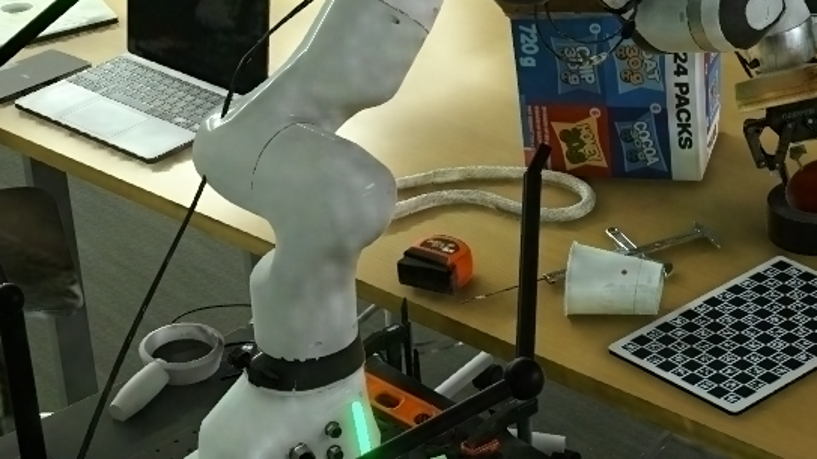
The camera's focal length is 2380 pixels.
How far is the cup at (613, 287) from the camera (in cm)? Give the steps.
Real span ≈ 7.2 cm
Edge pixels: (613, 253), (613, 314)
Span in the image = 314 - 253 = 61 px
Depth = focal length × real span / span in the image = 2380 × 7.2 / 61 = 280.9 cm
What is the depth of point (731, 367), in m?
2.695
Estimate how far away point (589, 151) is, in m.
3.128
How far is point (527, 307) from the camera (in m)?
2.241
